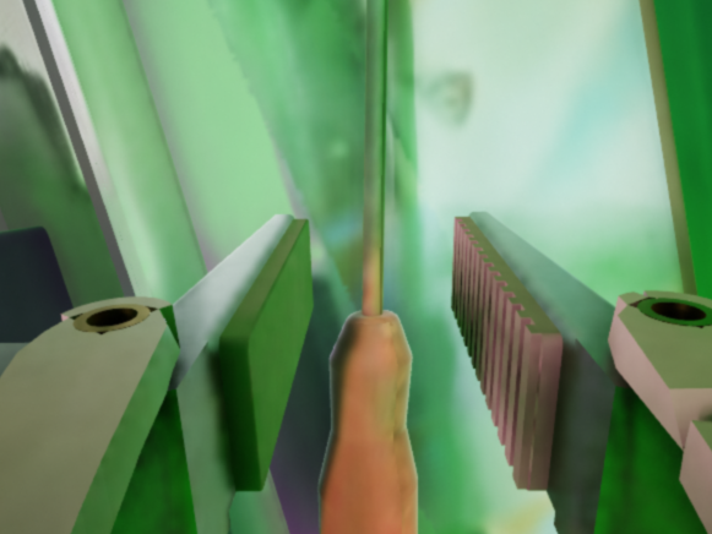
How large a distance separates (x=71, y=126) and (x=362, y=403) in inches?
4.20

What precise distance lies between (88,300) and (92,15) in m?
0.064

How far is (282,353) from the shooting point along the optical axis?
7.6 centimetres

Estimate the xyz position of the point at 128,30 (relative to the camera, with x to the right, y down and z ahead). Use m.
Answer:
(-0.060, -0.062, 0.145)

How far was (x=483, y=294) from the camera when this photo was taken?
0.079 meters

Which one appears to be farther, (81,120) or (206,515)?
(81,120)

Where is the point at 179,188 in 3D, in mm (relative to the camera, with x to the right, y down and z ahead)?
(-49, -22, 152)

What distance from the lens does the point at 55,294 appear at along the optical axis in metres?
0.133

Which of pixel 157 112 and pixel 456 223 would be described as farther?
pixel 157 112

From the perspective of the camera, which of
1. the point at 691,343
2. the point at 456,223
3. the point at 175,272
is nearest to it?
the point at 691,343

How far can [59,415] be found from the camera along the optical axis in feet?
0.105

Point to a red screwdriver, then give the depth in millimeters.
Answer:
(381, 464), 140 millimeters

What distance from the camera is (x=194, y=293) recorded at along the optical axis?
66 millimetres

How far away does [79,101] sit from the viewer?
0.108m

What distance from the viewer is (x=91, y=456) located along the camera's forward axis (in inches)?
1.11

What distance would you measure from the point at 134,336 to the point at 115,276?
0.081 meters

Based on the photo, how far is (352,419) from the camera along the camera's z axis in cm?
13.9

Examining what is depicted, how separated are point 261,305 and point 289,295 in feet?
0.062
